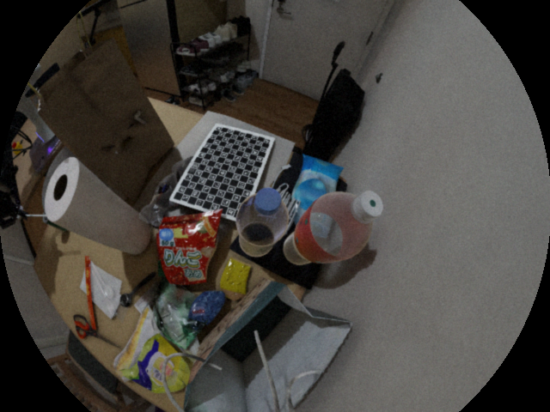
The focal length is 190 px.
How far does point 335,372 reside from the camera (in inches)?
6.54

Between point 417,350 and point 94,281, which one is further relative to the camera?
point 94,281

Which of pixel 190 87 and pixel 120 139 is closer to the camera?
pixel 120 139

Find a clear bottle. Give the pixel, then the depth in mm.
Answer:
(270,211), 214 mm

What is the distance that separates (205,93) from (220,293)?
65.37 inches

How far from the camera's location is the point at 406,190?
0.241 m

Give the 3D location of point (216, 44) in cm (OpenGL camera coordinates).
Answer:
(-50.6, 139.4, -116.5)

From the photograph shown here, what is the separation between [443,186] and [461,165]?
3.6cm

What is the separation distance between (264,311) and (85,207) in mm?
421

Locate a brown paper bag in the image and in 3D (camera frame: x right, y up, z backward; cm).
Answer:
[100,115], at (-37.7, 19.6, -25.5)

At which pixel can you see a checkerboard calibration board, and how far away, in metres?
(233, 168), 0.493 metres

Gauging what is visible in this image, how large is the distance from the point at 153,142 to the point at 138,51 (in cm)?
185.1

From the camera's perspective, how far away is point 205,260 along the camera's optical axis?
1.253 ft

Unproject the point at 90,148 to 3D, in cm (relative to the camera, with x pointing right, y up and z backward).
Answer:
(-38.1, 11.8, -24.9)

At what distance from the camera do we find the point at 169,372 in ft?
0.889

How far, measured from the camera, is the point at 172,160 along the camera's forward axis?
509 millimetres

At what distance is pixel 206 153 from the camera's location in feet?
1.636

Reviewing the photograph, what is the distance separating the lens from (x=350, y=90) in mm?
834

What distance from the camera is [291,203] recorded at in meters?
0.467

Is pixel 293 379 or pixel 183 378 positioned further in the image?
pixel 183 378
